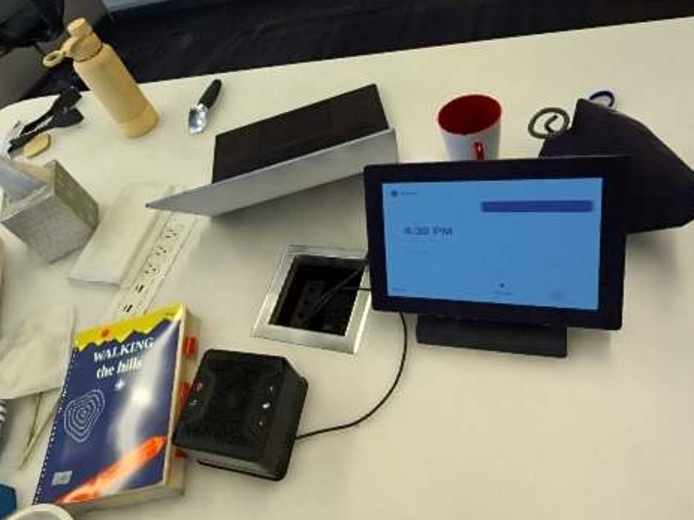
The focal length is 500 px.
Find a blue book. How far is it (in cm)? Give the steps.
Location: (109, 435)
Edge pixels: (107, 509), (125, 319)
Apparent size = √((125 − 107)² + (509 − 319)²) = 191 px
Physical size ≈ 24.5 cm
Depth = focal length × physical size ÷ apparent size = 500 × 24.5 ÷ 191 = 64.1 cm
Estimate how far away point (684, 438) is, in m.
0.47
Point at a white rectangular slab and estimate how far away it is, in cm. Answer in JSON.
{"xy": [127, 230], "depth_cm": 91.7}
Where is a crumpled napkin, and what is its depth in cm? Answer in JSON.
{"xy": [39, 347], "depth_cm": 79.6}
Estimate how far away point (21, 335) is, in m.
0.82
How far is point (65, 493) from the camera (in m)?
0.59
